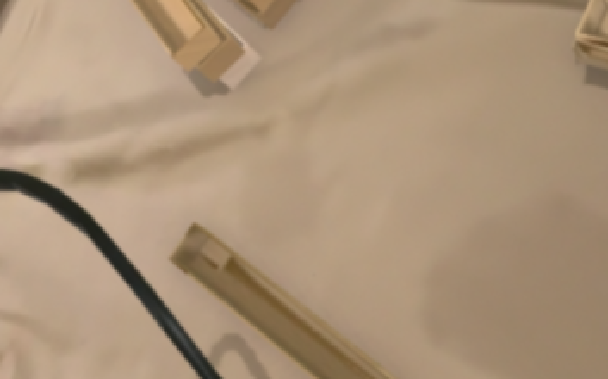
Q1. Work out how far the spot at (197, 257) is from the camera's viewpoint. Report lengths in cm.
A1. Around 58.4 cm.

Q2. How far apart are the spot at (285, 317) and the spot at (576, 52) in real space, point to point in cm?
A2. Around 17.4 cm.

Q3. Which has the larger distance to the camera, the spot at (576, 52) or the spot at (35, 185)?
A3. The spot at (576, 52).

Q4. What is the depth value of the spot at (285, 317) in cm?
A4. Around 55.1 cm.

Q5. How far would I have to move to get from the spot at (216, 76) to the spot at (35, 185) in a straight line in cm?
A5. Around 24.7 cm.

